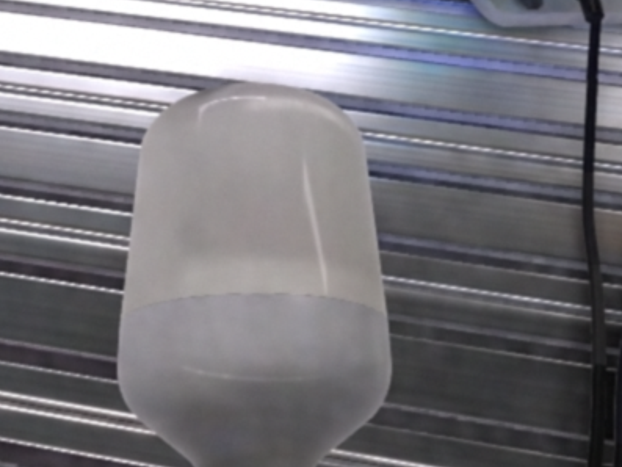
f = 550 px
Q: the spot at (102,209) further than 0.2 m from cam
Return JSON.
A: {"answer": true}
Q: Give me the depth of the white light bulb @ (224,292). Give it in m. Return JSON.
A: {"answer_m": 0.164}
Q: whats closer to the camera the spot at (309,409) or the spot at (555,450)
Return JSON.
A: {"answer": "spot at (309,409)"}
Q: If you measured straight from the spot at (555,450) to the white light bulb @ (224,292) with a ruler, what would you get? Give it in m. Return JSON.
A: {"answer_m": 0.183}
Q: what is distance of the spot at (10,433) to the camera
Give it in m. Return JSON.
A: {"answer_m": 0.232}
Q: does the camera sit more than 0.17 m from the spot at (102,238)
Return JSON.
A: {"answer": true}
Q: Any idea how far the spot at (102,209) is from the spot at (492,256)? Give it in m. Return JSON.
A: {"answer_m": 0.204}
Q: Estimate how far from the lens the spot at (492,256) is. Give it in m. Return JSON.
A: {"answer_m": 0.294}
